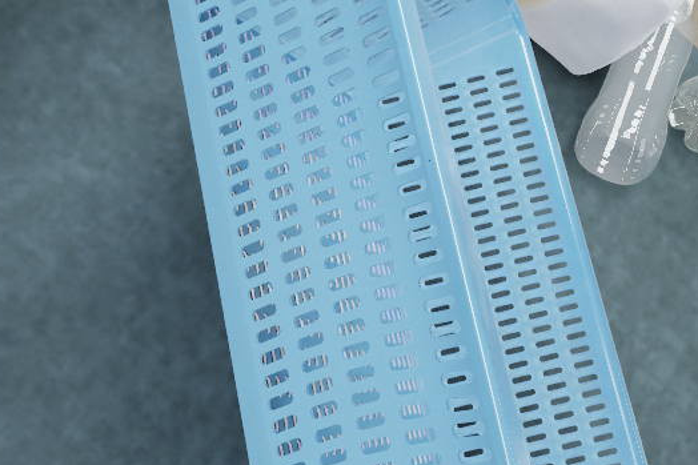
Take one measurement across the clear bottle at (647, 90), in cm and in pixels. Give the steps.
Real size ≈ 4.8 cm
Edges: (606, 75), (672, 100)
Size in the image = √((672 - 606)² + (100 - 75)²) = 71 px
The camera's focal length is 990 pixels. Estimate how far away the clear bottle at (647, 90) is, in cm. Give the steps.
Distance = focal length × real size / size in the image = 990 × 4.8 / 71 = 66.9 cm
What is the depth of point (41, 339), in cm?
47.3
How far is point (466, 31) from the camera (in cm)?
55.2
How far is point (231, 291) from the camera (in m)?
0.342
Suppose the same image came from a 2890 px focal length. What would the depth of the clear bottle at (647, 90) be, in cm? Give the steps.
Distance = focal length × real size / size in the image = 2890 × 4.8 / 71 = 195.4 cm
